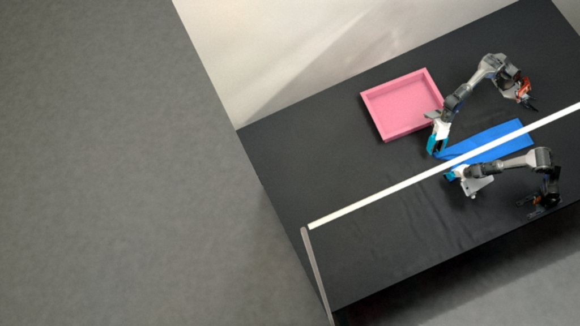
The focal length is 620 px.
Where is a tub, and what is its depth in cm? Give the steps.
Location: (402, 103)
Endpoints: (372, 118), (439, 91)
Size in the image = √((439 - 372)² + (118 - 91)²) = 72 px
Physical size ≈ 35.9 cm
Depth = focal length × physical size / size in the image = 620 × 35.9 / 72 = 309.1 cm
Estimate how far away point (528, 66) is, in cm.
313.1
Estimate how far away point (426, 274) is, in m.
3.476
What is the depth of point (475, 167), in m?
2.573
